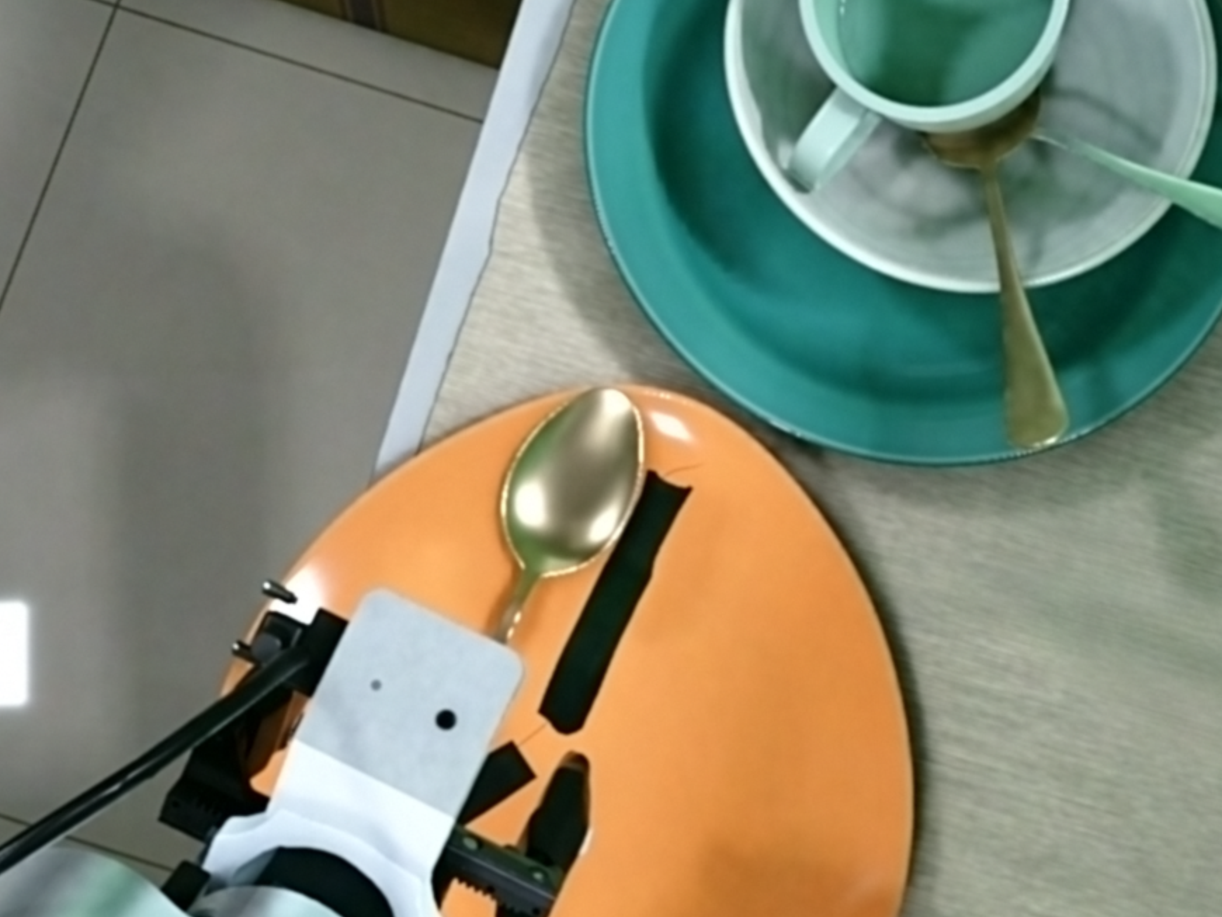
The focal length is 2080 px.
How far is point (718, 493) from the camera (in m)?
0.745
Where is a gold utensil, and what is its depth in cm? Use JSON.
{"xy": [1024, 367], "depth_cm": 67.0}
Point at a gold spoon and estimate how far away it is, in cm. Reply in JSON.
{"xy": [563, 471], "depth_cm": 74.3}
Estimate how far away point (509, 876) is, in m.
0.574
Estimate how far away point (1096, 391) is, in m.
0.738
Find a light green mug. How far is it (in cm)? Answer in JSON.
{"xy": [948, 10], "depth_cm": 74.7}
